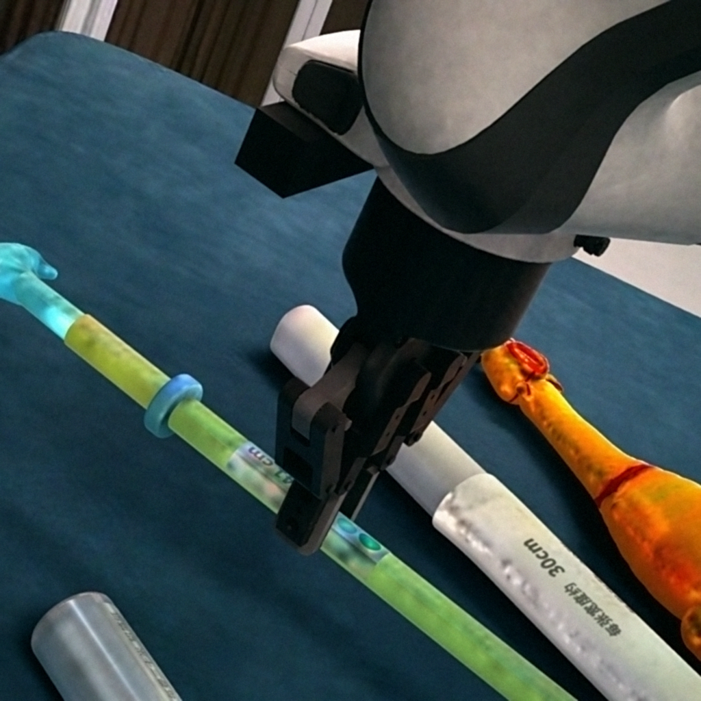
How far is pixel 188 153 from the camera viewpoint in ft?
3.750

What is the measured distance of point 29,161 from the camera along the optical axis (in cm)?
105.7

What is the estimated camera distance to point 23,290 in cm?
77.5

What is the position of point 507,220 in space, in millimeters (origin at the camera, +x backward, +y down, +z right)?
(-464, -36, 43)

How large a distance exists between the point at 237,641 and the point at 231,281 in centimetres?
31.2

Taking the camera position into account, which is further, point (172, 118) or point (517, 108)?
point (172, 118)

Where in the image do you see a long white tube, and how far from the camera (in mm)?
(509,525), 858 mm

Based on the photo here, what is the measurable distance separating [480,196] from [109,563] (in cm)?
37.9

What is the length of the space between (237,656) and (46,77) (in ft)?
1.768

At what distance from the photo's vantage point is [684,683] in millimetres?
800

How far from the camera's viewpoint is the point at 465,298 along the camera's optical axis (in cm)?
62.3

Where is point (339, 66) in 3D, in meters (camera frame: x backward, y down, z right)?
(-0.621, -0.105, -0.004)

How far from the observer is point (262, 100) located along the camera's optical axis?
6.035 feet

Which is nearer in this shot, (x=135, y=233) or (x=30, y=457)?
(x=30, y=457)

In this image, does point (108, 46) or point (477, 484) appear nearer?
point (477, 484)

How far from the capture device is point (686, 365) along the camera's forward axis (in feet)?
3.777

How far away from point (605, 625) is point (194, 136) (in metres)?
0.503

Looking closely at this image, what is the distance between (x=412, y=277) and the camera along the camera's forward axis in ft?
2.042
